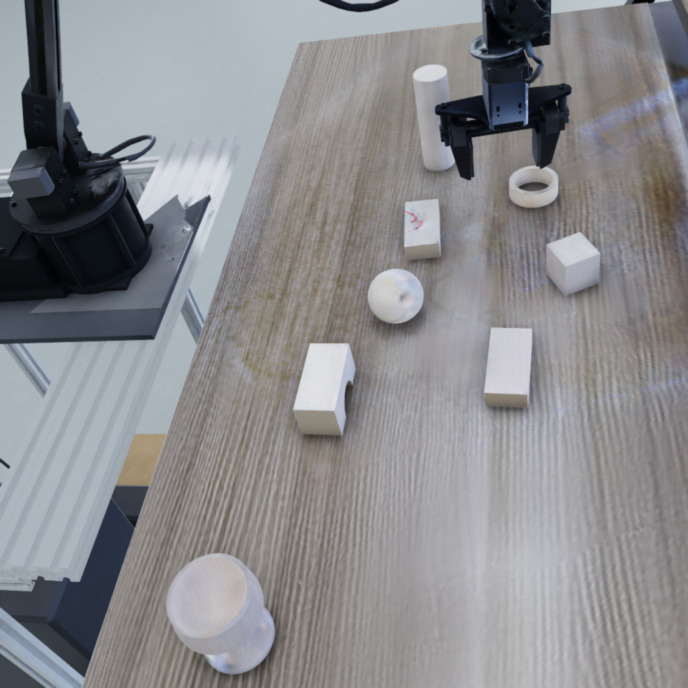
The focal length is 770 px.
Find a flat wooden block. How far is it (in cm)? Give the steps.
Pixel: (499, 375)
Edge pixels: (487, 365), (530, 368)
Size in the image = √((530 − 487)² + (368 − 365)²) = 43 px
Real size ≈ 3.0 cm
Distance = focal length × real size ÷ size in the image = 770 × 3.0 ÷ 43 = 53.7 cm
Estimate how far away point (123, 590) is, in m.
0.488
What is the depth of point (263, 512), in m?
0.508
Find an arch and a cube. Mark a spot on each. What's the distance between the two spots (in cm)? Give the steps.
Arch: at (321, 363), depth ≈ 54.8 cm
Cube: at (577, 254), depth ≈ 57.4 cm
Offset in the image plane ≈ 20.6 cm
Depth offset = 57.4 − 54.8 = 2.6 cm
Total distance = √(offset in the image plane² + depth offset²) = √(20.6² + 2.6²) = 20.8 cm
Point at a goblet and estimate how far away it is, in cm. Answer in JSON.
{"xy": [231, 639], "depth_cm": 40.1}
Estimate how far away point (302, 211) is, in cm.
72.2
